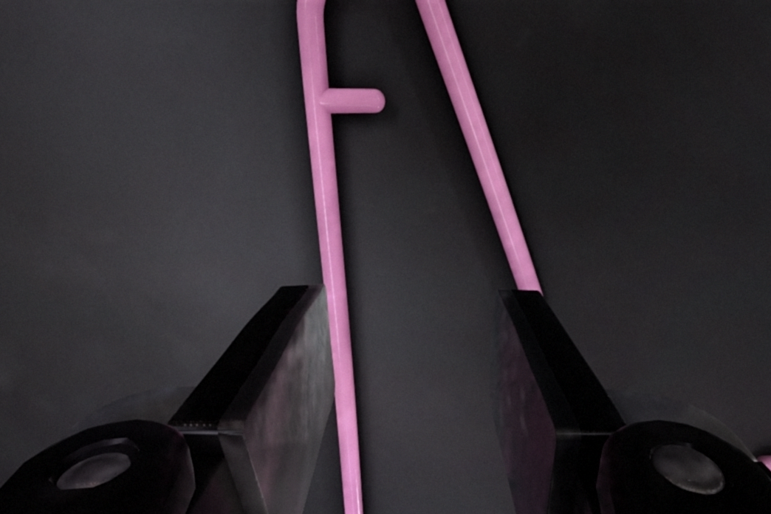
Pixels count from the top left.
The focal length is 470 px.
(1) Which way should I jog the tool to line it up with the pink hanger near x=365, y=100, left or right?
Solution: left
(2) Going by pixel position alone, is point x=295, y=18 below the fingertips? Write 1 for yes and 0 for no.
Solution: 0
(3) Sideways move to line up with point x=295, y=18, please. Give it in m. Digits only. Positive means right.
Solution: -0.031
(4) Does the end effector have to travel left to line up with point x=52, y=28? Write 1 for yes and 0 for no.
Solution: 1
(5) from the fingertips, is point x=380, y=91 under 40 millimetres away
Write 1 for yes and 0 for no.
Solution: 0
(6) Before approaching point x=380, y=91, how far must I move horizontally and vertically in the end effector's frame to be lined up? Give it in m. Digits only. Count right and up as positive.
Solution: -0.009, 0.041
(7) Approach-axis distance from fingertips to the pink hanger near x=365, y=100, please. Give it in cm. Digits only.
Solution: 6.6
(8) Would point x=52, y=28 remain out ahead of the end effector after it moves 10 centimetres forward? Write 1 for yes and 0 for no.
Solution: 0
